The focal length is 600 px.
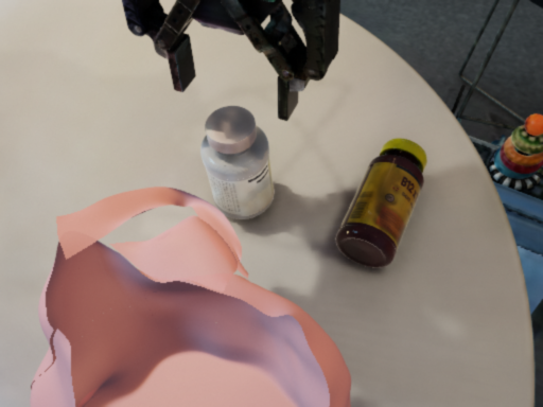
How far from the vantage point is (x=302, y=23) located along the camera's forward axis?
1.137 feet

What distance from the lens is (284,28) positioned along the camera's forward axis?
376mm

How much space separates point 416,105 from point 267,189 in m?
0.184

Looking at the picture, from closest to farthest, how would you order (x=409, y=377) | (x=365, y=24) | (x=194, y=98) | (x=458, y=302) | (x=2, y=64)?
(x=409, y=377) < (x=458, y=302) < (x=194, y=98) < (x=2, y=64) < (x=365, y=24)

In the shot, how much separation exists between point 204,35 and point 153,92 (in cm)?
9.7

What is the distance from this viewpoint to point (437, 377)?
0.434m

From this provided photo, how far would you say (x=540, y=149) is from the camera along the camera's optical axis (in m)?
1.226

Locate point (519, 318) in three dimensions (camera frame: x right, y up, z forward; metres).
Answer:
(0.189, -0.088, 0.454)

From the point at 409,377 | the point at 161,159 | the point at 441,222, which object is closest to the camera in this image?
the point at 409,377

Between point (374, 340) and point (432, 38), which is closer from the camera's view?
point (374, 340)

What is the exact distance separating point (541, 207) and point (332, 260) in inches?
33.65

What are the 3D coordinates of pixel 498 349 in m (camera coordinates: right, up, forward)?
(0.169, -0.108, 0.442)

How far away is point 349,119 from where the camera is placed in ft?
1.900

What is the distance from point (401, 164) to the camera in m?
0.483

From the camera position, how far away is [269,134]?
576mm

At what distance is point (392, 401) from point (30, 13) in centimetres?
59.6

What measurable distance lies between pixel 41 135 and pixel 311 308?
328 millimetres

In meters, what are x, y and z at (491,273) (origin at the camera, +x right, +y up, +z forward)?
(0.176, -0.056, 0.477)

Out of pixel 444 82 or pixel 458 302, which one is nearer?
pixel 458 302

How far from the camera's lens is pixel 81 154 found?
0.580 metres

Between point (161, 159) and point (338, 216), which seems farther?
point (161, 159)

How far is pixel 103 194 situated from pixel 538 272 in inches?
42.10

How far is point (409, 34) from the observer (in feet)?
7.251
